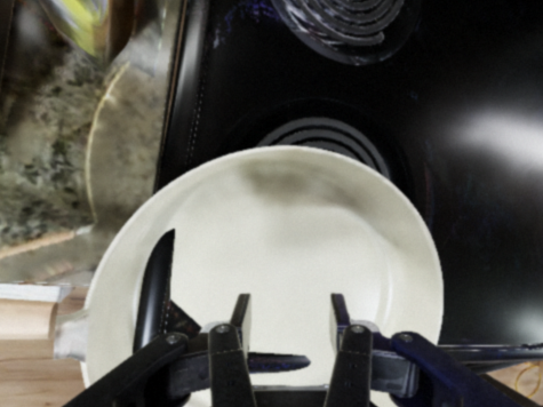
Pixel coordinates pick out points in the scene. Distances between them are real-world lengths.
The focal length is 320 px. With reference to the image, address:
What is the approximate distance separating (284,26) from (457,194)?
0.272 m

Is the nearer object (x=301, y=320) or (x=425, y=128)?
(x=301, y=320)

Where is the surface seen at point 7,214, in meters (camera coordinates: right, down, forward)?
(-0.236, 0.010, 0.305)

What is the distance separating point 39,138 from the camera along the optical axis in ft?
1.015

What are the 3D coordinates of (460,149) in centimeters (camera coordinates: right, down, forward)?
(22.7, -6.5, 36.9)

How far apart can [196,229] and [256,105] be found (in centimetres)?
12.5

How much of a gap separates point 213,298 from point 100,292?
9.4cm

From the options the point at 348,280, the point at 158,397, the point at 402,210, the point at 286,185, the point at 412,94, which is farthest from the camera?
the point at 412,94

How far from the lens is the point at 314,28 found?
33.9cm

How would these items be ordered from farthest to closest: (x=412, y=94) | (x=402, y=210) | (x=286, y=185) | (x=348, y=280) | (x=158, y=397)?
(x=412, y=94), (x=348, y=280), (x=286, y=185), (x=402, y=210), (x=158, y=397)

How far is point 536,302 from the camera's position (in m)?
0.417

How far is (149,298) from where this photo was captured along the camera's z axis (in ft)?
0.905

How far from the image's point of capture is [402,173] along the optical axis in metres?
0.352

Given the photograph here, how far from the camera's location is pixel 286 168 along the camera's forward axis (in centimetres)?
28.4

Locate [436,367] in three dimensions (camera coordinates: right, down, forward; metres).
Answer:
(0.056, 0.055, 0.103)

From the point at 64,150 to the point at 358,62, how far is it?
299mm

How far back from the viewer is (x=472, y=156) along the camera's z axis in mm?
375

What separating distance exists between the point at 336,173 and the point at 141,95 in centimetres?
21.0

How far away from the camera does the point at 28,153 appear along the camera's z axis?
0.308 metres

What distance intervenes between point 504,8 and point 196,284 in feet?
1.585

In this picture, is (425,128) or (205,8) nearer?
(205,8)

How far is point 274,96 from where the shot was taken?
30.4 cm
